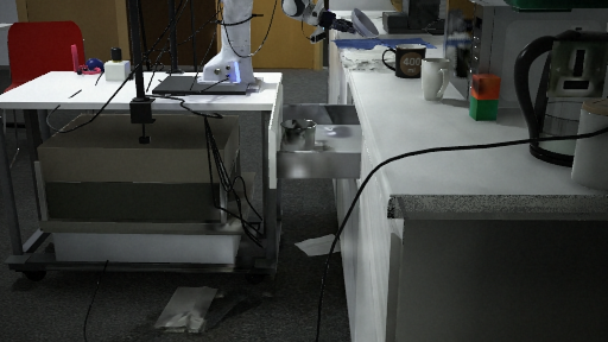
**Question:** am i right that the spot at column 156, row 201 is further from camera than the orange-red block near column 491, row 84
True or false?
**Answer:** true

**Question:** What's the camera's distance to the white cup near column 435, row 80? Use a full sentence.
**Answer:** The range from the camera to the white cup near column 435, row 80 is 1.7 metres.

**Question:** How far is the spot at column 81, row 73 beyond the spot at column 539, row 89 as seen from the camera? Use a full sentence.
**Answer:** How much farther the spot at column 81, row 73 is than the spot at column 539, row 89 from the camera: 1.5 metres.

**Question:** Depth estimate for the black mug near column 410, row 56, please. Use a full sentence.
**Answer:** The black mug near column 410, row 56 appears at a camera distance of 1.9 metres.

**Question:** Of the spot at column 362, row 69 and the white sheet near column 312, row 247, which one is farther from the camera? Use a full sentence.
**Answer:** Checking the white sheet near column 312, row 247 against the spot at column 362, row 69, the farther from the camera turns out to be the white sheet near column 312, row 247.

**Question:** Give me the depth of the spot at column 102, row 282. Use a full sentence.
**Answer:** Measured from the camera, the spot at column 102, row 282 is 2.6 metres away.

